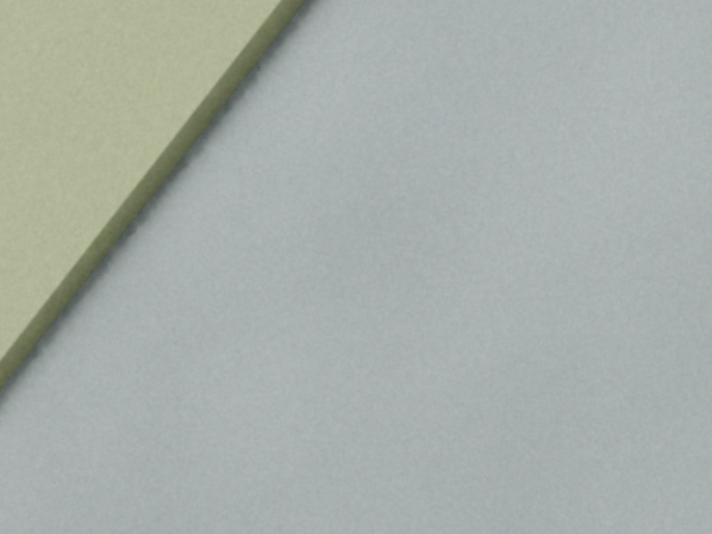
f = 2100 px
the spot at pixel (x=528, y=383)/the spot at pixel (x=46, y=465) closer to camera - the spot at pixel (x=528, y=383)
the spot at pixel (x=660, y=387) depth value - 44.2 centimeters
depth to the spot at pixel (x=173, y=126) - 60.0 centimeters
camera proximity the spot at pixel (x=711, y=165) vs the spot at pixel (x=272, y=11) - the spot at pixel (x=711, y=165)
